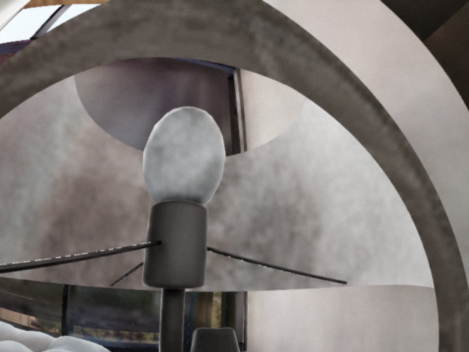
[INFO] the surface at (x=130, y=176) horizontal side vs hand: left
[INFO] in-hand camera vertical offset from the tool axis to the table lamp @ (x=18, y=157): 8.3 centimeters up
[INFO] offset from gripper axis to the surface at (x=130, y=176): 9.3 centimeters left; 9.5 centimeters up
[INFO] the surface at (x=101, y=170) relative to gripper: 11.6 centimeters left; 9.7 centimeters up; 14.9 centimeters forward
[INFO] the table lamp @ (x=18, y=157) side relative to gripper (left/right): left
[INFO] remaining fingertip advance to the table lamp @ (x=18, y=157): 4.1 centimeters
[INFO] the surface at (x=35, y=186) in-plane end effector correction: 14.0 centimeters left; 6.8 centimeters up
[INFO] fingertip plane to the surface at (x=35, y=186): 7.1 centimeters
